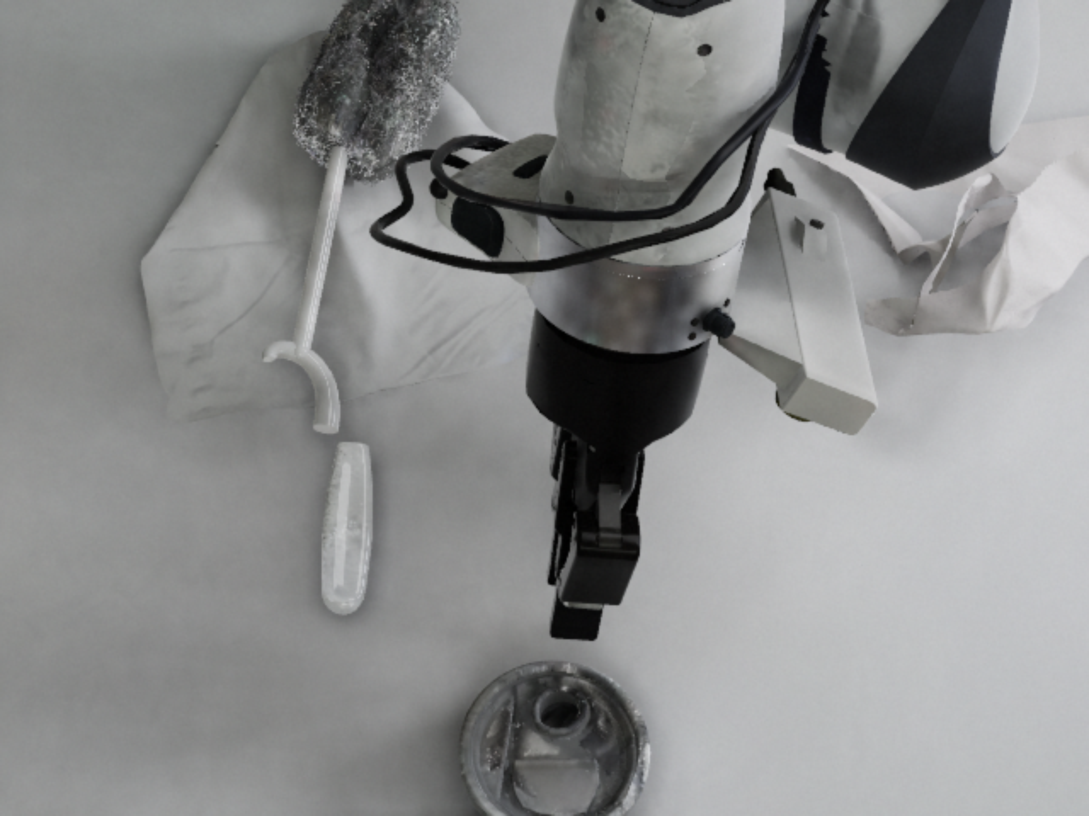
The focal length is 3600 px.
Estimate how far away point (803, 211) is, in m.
1.57
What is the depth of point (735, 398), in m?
1.73
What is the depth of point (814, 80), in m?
1.47
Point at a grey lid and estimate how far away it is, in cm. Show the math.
Position in the image: (560, 711)
Edge pixels: (459, 737), (648, 737)
Span in pixels = 648 - 459 = 189 px
Real span ≈ 8.5 cm
Distance = focal length × real span / span in pixels = 3600 × 8.5 / 189 = 161.9 cm
